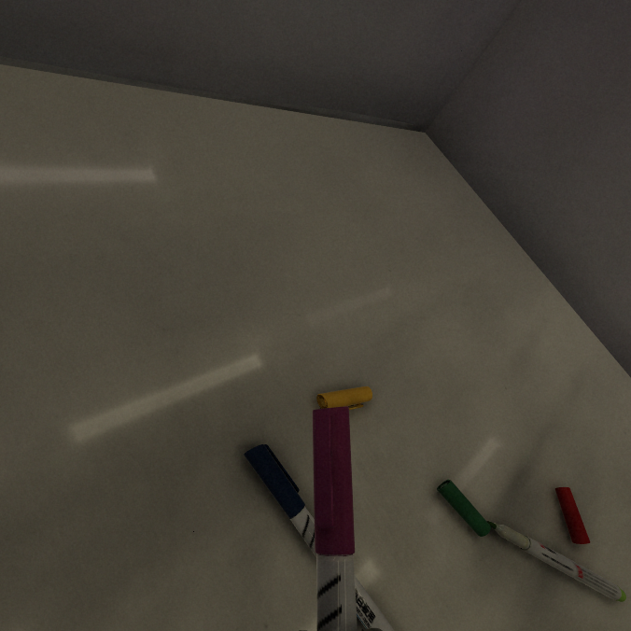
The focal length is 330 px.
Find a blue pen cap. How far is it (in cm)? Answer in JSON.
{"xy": [275, 478], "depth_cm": 17.7}
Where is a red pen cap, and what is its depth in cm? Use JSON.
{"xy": [574, 515], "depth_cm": 27.1}
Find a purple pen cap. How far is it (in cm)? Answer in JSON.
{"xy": [338, 490], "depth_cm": 9.3}
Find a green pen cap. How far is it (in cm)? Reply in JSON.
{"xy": [454, 499], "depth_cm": 22.5}
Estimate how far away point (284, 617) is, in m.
0.159
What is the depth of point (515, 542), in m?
0.236
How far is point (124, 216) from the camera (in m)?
0.228
